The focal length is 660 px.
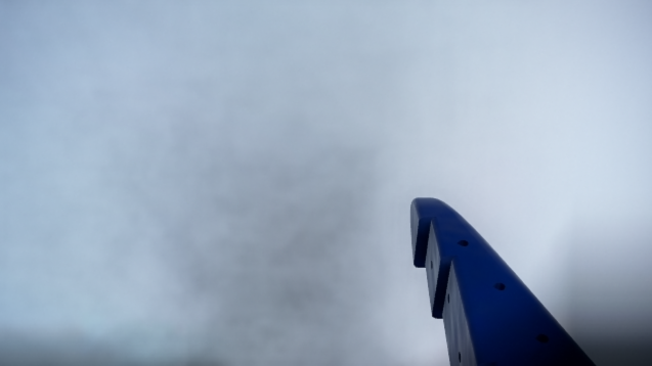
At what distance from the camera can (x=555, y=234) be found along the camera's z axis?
14.3cm

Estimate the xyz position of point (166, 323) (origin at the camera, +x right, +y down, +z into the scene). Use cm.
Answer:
(-3.7, 3.2, 15.2)

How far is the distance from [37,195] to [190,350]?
0.049m

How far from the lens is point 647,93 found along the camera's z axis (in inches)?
5.13

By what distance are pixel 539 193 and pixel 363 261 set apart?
4.0 centimetres

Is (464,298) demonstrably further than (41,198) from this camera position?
No

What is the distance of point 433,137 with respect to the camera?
0.439ft

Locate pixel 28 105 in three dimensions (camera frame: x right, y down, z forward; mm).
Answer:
(-59, -15, 131)

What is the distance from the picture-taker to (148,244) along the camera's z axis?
14.4cm

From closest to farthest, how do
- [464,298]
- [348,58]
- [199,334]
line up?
[464,298], [348,58], [199,334]

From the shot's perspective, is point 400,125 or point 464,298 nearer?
point 464,298

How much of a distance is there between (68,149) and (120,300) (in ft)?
0.121

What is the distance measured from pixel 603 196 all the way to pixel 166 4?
0.097 meters

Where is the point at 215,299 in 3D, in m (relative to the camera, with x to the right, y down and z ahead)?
(-0.025, 0.026, 0.149)

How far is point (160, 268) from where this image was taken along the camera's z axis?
0.146m

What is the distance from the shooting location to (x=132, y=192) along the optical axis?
0.455ft

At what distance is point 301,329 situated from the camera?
152 millimetres

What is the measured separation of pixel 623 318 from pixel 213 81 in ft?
0.348

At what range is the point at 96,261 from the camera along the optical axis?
0.145 m

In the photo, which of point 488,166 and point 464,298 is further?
point 488,166

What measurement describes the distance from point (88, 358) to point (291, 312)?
50mm

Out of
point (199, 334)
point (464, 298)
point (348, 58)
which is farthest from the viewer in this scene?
point (199, 334)

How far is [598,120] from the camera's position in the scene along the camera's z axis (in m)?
0.133
